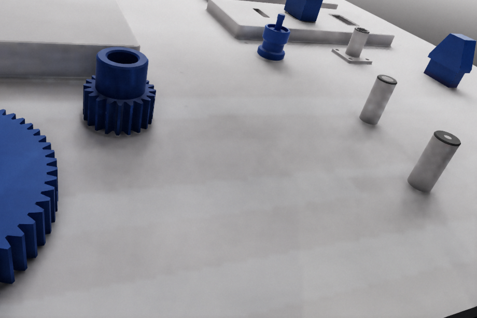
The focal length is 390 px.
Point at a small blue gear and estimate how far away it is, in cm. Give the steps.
Position in the image: (129, 91)
Opposite edges: (118, 135), (121, 47)
Size in the image = sqrt((121 - 118)^2 + (135 - 47)^2) = 88 px
Physical size: about 2.7 cm
Depth = focal length * physical size / size in the image = 390 * 2.7 / 88 = 12.0 cm
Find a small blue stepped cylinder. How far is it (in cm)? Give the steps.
Position in the image: (280, 34)
Opposite edges: (269, 59), (280, 13)
Size in the image = sqrt((280 - 269)^2 + (59 - 13)^2) = 47 px
Physical size: about 2.3 cm
Depth = focal length * physical size / size in the image = 390 * 2.3 / 47 = 19.1 cm
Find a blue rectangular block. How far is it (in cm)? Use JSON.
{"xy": [302, 2], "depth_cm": 23.7}
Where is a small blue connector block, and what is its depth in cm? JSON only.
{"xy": [453, 50], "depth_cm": 20.7}
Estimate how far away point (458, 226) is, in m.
0.112
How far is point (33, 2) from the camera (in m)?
0.164
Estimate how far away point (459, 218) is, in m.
0.115
